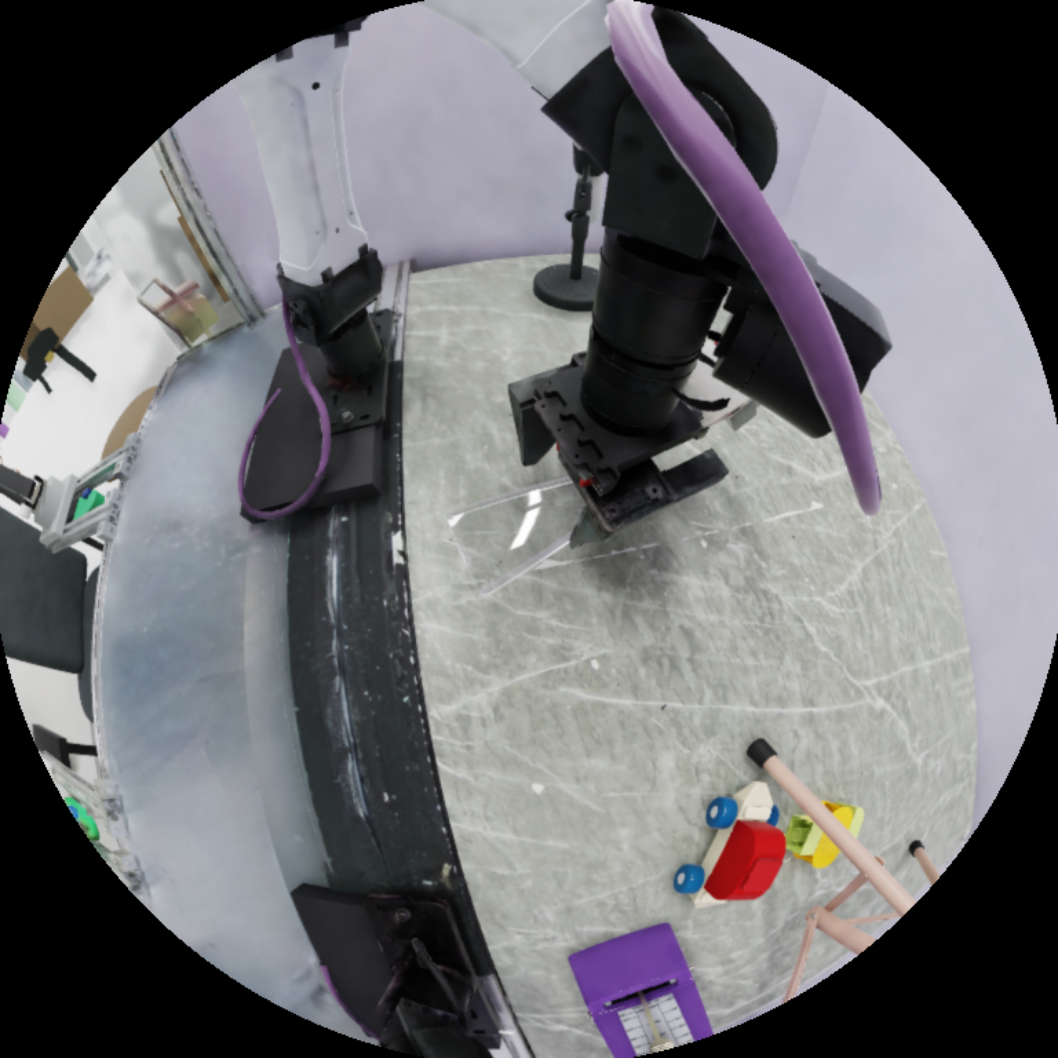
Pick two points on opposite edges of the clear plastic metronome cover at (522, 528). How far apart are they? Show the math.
Actual size ≈ 6.4 cm
Endpoints: (505, 493), (539, 562)
Size in the image = √((539 − 505)² + (562 − 493)²) = 77 px
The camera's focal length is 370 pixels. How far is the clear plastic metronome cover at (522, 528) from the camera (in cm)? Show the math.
Depth = focal length × actual size ÷ size in the image = 370 × 6.4 ÷ 77 = 30.8 cm
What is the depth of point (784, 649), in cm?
26.6
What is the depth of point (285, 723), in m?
0.241
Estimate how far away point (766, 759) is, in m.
0.208
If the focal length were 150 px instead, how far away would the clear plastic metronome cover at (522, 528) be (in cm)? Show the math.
Depth = focal length × actual size ÷ size in the image = 150 × 6.4 ÷ 77 = 12.5 cm
